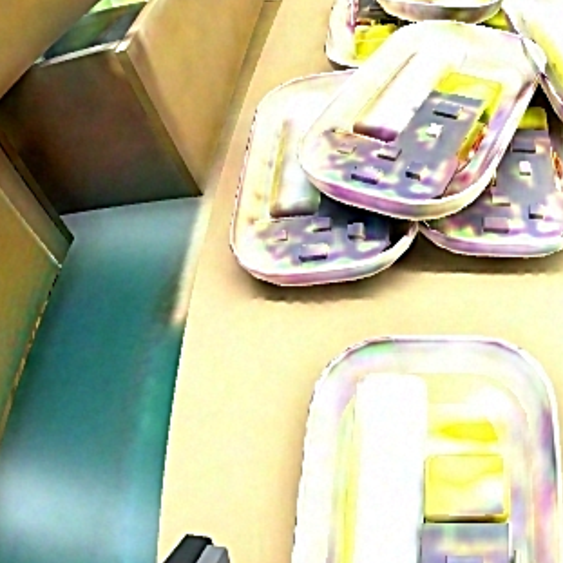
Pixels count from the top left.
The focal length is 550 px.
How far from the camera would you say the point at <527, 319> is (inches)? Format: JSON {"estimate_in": 5}
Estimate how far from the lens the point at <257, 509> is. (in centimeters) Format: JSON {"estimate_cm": 12}
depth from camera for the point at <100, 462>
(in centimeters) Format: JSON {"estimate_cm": 14}
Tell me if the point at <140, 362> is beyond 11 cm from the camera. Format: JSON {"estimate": true}
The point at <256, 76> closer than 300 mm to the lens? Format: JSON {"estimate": true}
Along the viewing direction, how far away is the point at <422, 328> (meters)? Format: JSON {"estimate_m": 0.13}
